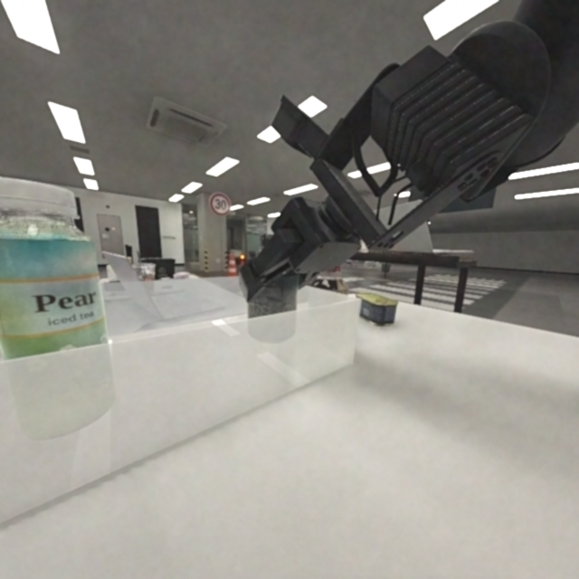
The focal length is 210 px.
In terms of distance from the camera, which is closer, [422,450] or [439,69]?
[439,69]

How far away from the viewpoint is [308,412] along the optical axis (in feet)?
0.64

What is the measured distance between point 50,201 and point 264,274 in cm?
15.9

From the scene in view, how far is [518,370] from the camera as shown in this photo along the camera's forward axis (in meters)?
0.28

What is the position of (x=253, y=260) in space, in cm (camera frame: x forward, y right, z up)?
(21.7, -3.7, 3.0)

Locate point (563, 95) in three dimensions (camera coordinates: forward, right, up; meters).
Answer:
(0.127, 0.166, 0.118)

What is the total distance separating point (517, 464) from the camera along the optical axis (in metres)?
0.15

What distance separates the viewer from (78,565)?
0.10 m

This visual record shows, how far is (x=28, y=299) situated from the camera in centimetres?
13.4

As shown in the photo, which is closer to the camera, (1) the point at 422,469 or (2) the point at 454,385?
(1) the point at 422,469

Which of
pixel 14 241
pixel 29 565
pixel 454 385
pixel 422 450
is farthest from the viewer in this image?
pixel 454 385

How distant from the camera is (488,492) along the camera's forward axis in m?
0.13

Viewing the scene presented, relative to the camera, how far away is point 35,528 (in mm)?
110

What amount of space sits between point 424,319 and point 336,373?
13.28 inches

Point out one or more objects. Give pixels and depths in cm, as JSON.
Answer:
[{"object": "laptop", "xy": [126, 263], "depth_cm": 61.0}]

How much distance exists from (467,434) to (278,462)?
0.523ft

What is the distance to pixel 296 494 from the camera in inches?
5.08

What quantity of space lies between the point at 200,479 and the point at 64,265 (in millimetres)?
169
